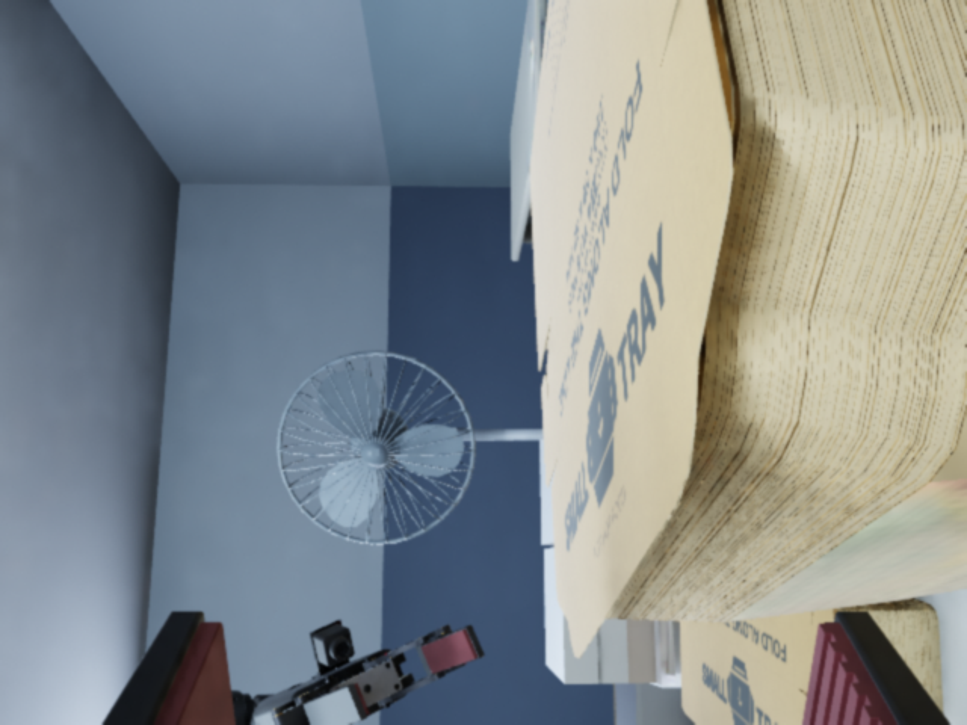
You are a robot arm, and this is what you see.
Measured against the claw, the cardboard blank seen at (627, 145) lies right.
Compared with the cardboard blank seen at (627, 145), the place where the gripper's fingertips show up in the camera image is lower.
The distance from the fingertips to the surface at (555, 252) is 17.1 centimeters.
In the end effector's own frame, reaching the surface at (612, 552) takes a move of 2.1 centimeters to the right, 1.2 centimeters down and 3.9 centimeters forward.
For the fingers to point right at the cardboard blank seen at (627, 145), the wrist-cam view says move up.
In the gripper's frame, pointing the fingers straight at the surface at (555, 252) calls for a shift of 1.8 centimeters to the right and 1.6 centimeters up.
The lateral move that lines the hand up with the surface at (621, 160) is 2.2 centimeters to the right.
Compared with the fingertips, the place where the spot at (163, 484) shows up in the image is higher.
